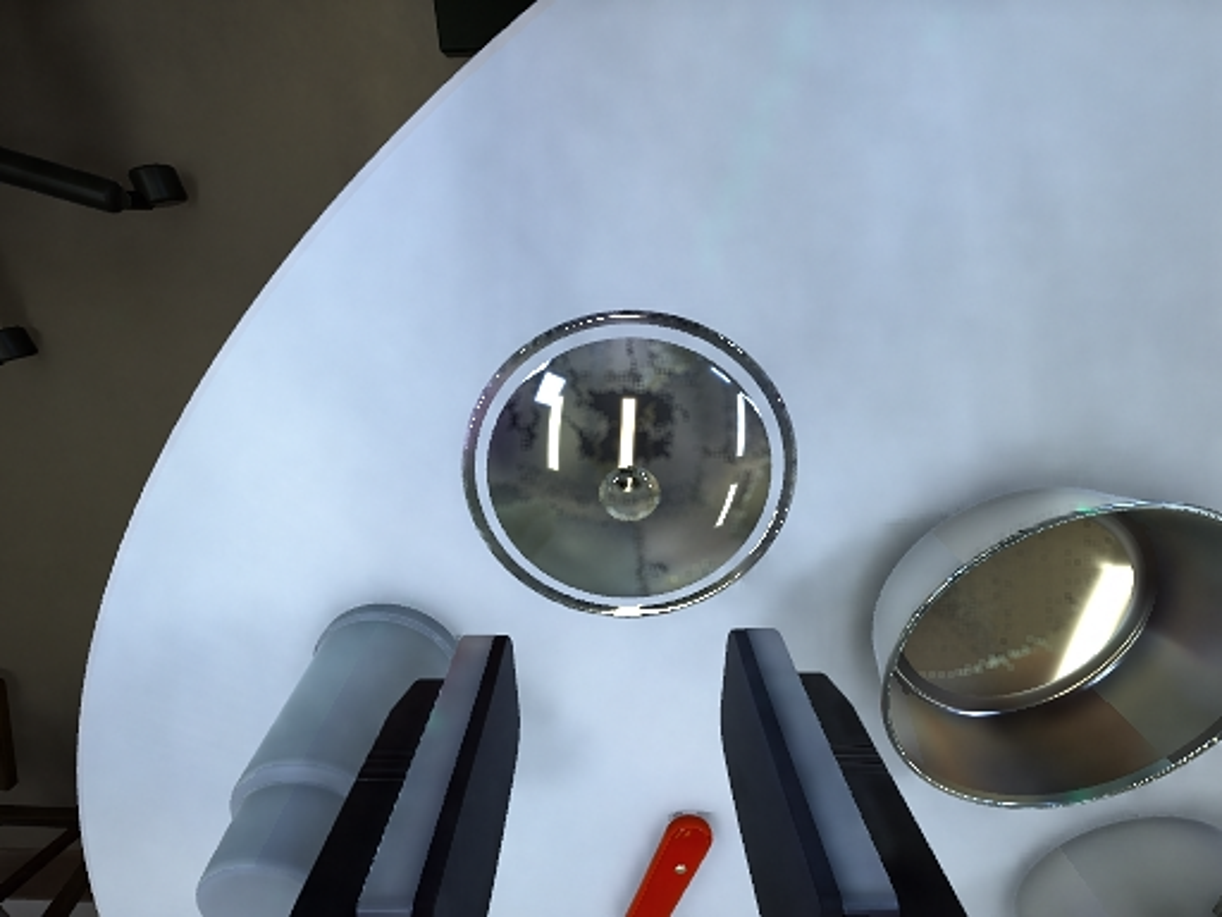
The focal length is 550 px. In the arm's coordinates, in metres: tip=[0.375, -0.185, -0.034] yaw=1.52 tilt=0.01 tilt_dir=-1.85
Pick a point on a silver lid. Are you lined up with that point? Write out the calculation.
Silver lid: pixel (590, 509)
Going straight down, the gripper lands at: (618, 491)
Gap right in the image ≈ -0.008 m
Gap up in the image ≈ -0.007 m
Image right, in the arm's axes = (cos(yaw), sin(yaw)) = (cos(1.52), sin(1.52)) = (0.051, 0.999)
Image up, in the arm's axes = (-sin(yaw), cos(yaw)) = (-0.999, 0.051)
Move = gap right * image right + gap up * image up = -0.008 * (0.051, 0.999) + (-0.007) * (-0.999, 0.051) = (0.007, -0.008) m
Target = tip + move = (0.375, -0.185) + (0.007, -0.008) = (0.382, -0.193) m
Distance to move = sqrt(0.007^2 + (-0.008)^2) = 0.011 m
Lined up (within 0.02 m)? 0.011 < 0.02, so yes
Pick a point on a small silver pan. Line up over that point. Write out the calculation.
Small silver pan: pixel (1084, 622)
Going straight down, the gripper lands at: (618, 491)
Gap right in the image ≈ 0.142 m
Gap up in the image ≈ -0.048 m
Image right, in the arm's axes = (cos(yaw), sin(yaw)) = (cos(1.52), sin(1.52)) = (0.051, 0.999)
Image up, in the arm's axes = (-sin(yaw), cos(yaw)) = (-0.999, 0.051)
Move = gap right * image right + gap up * image up = 0.142 * (0.051, 0.999) + (-0.048) * (-0.999, 0.051) = (0.055, 0.139) m
Target = tip + move = (0.375, -0.185) + (0.055, 0.139) = (0.430, -0.046) m
Distance to move = sqrt(0.055^2 + 0.139^2) = 0.149 m
Lined up to begin with (within 0.02 m)? 0.149 >= 0.02, so no
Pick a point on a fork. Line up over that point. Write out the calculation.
Fork: pixel (690, 851)
Going straight down, the gripper lands at: (618, 491)
Gap right in the image ≈ 0.026 m
Gap up in the image ≈ -0.144 m
Image right, in the arm's axes = (cos(yaw), sin(yaw)) = (cos(1.52), sin(1.52)) = (0.051, 0.999)
Image up, in the arm's axes = (-sin(yaw), cos(yaw)) = (-0.999, 0.051)
Move = gap right * image right + gap up * image up = 0.026 * (0.051, 0.999) + (-0.144) * (-0.999, 0.051) = (0.145, 0.019) m
Target = tip + move = (0.375, -0.185) + (0.145, 0.019) = (0.520, -0.166) m
Distance to move = sqrt(0.145^2 + 0.019^2) = 0.146 m
Lined up to begin with (within 0.02 m)? 0.146 >= 0.02, so no
